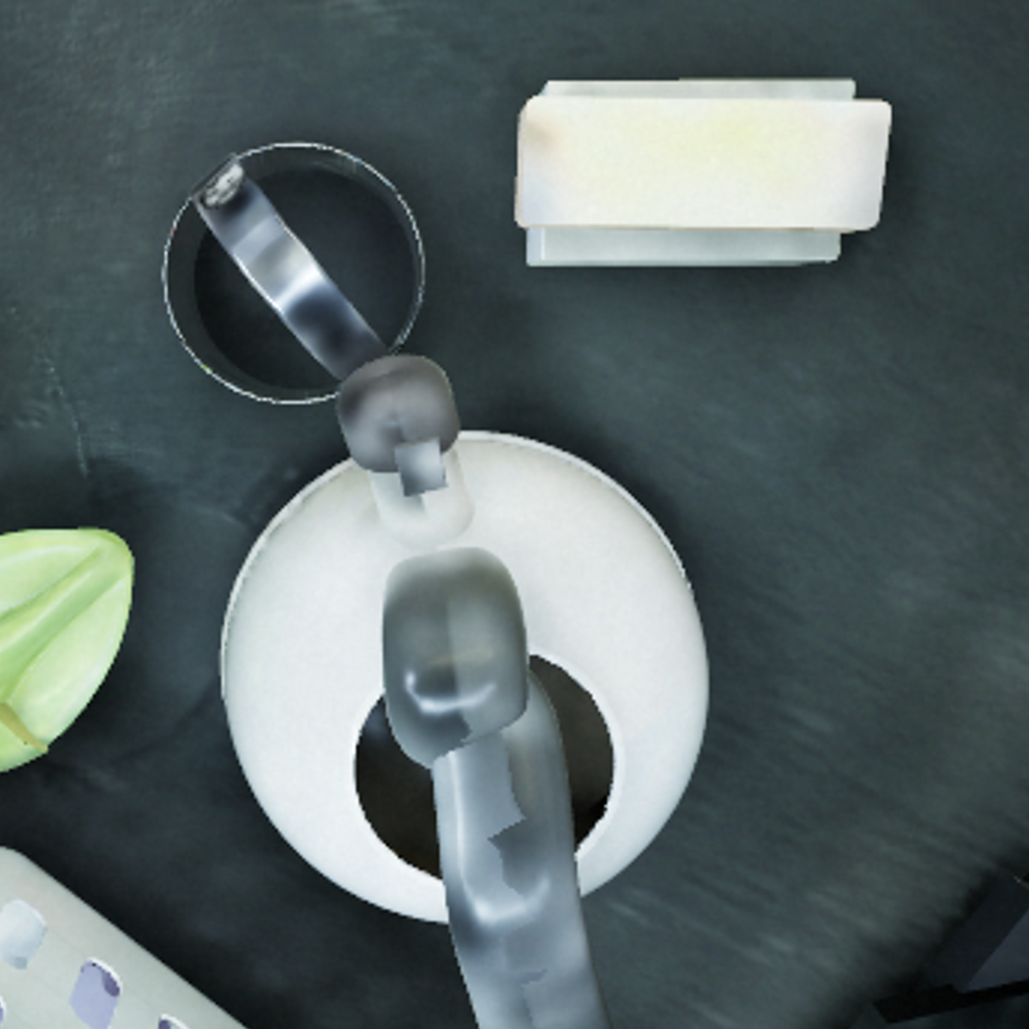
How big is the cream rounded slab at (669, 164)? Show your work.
Real size ≈ 7.8 cm
Opposite edges: (518, 162), (885, 167)
Apparent size = √((885 − 518)² + (167 − 162)²) = 367 px
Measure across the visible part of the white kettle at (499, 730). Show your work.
Real size ≈ 10.9 cm
Opposite edges: (221, 652), (687, 784)
Apparent size = √((687 − 221)² + (784 − 652)²) = 484 px
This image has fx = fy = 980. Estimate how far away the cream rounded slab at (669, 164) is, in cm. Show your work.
Distance from the camera = focal length × real size / apparent size = 980 × 7.8 / 367 = 20.8 cm
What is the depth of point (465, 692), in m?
0.142
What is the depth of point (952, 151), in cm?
23.9
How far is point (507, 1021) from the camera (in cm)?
15.6
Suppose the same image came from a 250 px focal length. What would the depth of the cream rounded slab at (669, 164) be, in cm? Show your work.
Distance from the camera = focal length × real size / apparent size = 250 × 7.8 / 367 = 5.3 cm
